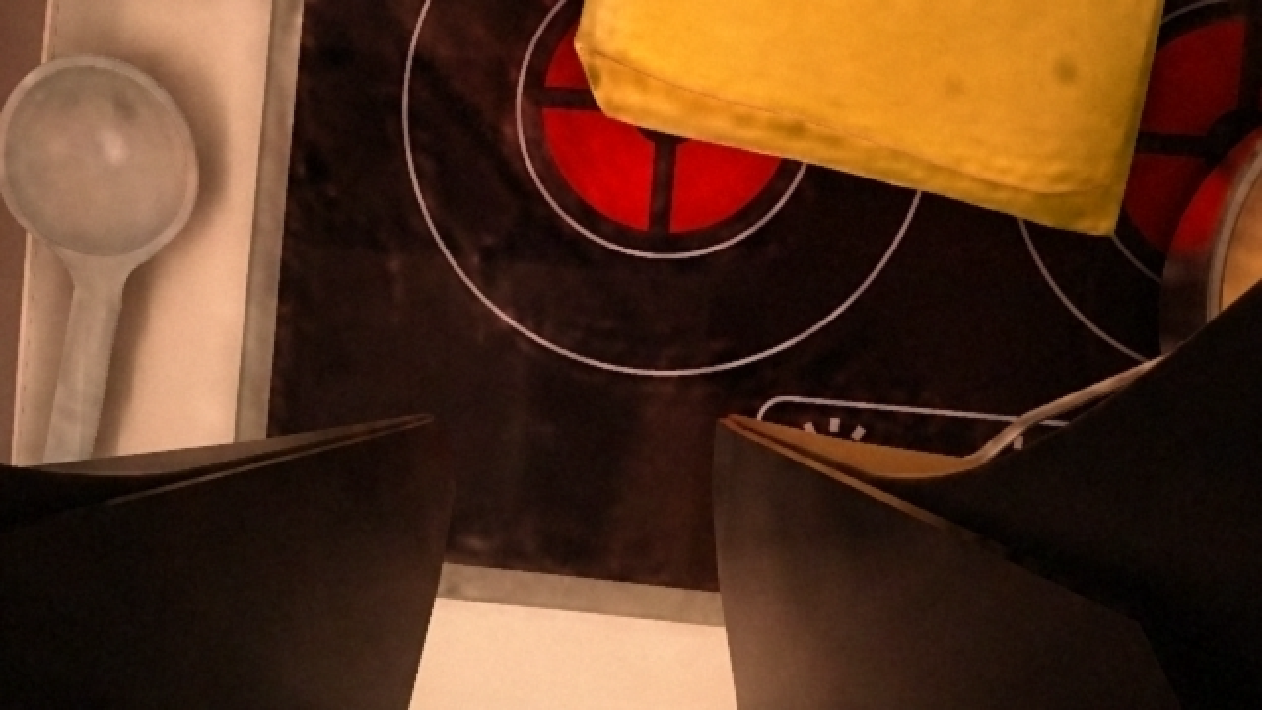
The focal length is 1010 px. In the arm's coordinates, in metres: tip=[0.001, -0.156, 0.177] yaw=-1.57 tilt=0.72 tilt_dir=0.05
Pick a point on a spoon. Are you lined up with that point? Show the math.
Spoon: at (133, 184)
Spot straight below the gripper: (622, 403)
Gap right in the picture ≈ -0.102 m
Gap up in the picture ≈ 0.045 m
Picture right, in the arm's axes = (cos(yaw), sin(yaw)) = (cos(-1.57), sin(-1.57)) = (0.001, -1.000)
Picture up, in the arm's axes = (-sin(yaw), cos(yaw)) = (1.000, 0.001)
Move = gap right * picture right + gap up * picture up = -0.102 * (0.001, -1.000) + 0.045 * (1.000, 0.001) = (0.045, 0.102) m
Goal = tip + move = (0.001, -0.156) + (0.045, 0.102) = (0.046, -0.054) m
Distance to move = sqrt(0.045^2 + 0.102^2) = 0.111 m
Lined up (within 0.02 m)? 0.111 >= 0.02, so no
